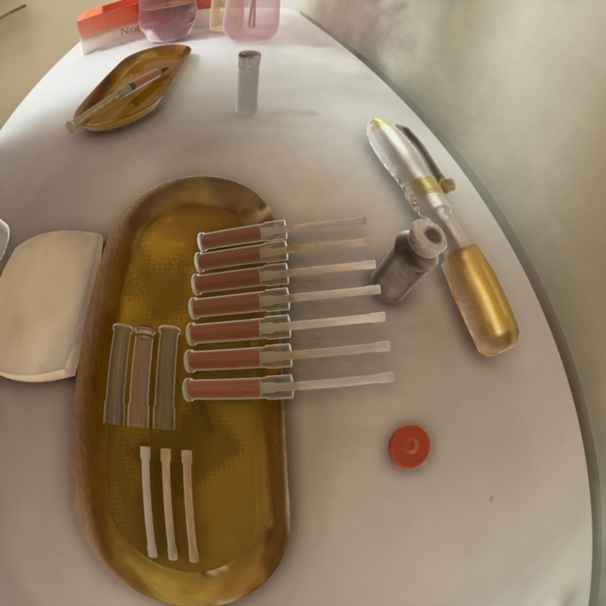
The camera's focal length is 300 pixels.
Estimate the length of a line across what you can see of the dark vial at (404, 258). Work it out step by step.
Real size ≈ 1.9 cm
Edges: (392, 246), (423, 276)
Size in the image = sqrt((423 - 392)^2 + (276 - 246)^2) = 43 px
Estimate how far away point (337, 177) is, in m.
0.186
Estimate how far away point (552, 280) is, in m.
0.176
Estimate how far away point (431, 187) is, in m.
0.162
